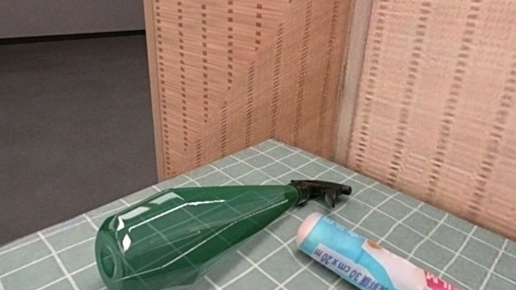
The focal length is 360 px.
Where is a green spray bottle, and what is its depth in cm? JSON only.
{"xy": [145, 248], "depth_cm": 29.5}
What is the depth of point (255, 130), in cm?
74.9
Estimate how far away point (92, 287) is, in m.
0.349
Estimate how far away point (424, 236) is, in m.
0.461
